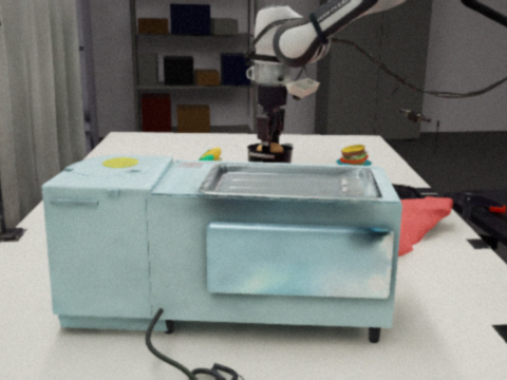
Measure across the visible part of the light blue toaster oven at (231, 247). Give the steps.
Real size: about 44.5 cm
Endpoints: (46, 239), (398, 256)
Size in the image = sqrt((398 - 46)^2 + (256 - 239)^2) = 352 px
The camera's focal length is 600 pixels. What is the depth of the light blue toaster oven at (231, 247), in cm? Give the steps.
Distance from the camera = focal length * real size / size in the image = 600 * 44.5 / 352 = 75.9 cm
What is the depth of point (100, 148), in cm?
181.0
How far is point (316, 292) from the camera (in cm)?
76.2
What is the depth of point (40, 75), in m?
1.608
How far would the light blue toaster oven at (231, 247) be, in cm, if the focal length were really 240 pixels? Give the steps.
Distance from the camera = focal length * real size / size in the image = 240 * 44.5 / 352 = 30.3 cm
